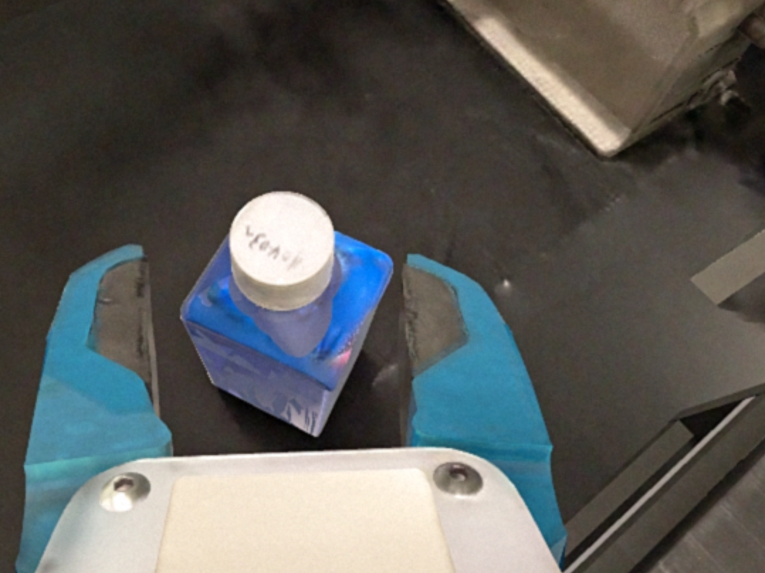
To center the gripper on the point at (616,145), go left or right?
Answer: Right.
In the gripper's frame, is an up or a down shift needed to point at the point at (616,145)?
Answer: Down.
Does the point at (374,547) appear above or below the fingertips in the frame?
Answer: Below.
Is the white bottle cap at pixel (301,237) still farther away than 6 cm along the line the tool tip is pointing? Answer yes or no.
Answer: No.
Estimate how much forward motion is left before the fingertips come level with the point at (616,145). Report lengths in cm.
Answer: ~26.8 cm.
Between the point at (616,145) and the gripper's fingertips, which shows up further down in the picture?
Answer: The gripper's fingertips.
